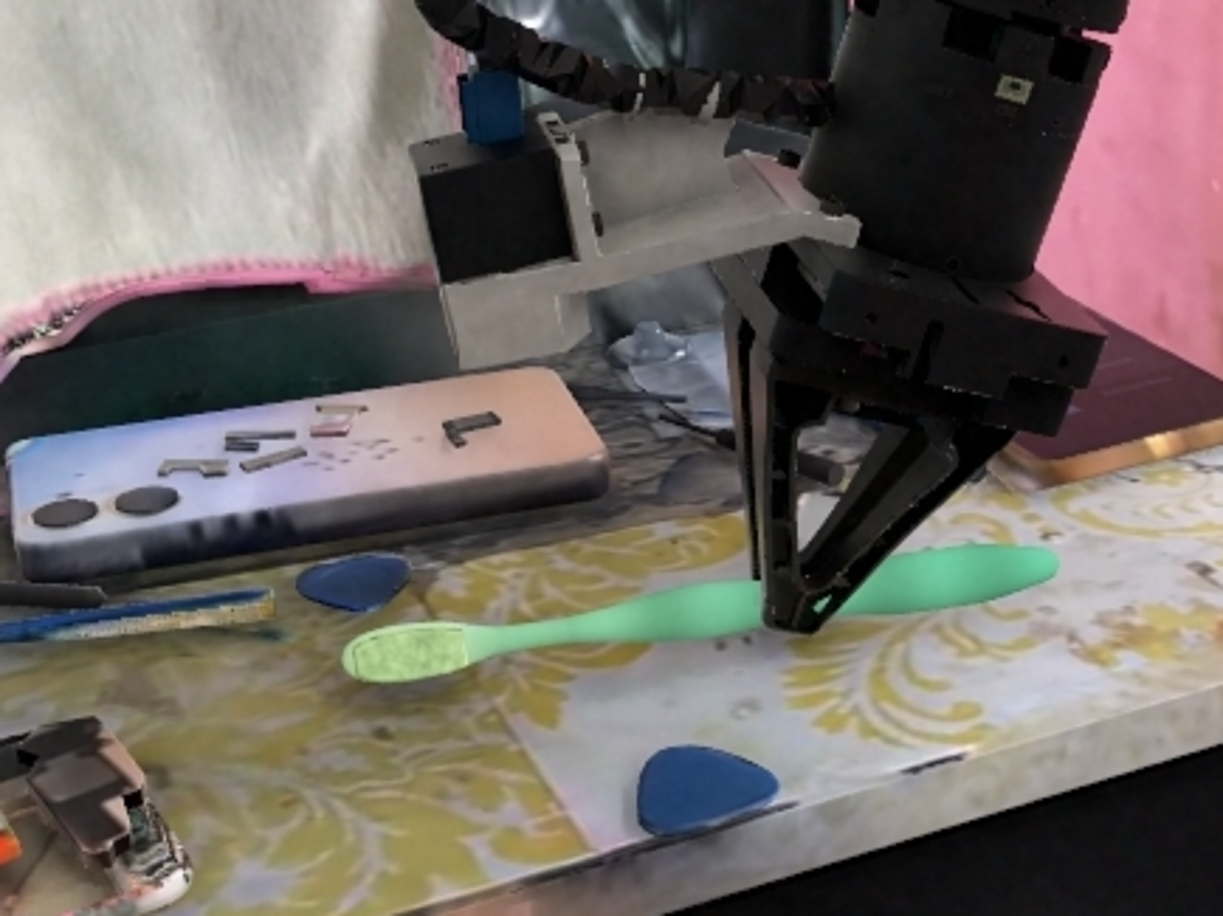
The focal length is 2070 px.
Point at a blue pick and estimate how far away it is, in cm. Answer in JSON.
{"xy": [691, 773], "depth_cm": 46.3}
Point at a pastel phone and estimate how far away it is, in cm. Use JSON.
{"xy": [545, 438], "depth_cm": 59.8}
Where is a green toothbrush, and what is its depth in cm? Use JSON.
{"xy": [384, 655], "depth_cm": 48.4}
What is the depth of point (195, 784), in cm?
47.0
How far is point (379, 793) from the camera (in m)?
0.465
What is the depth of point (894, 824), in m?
0.469
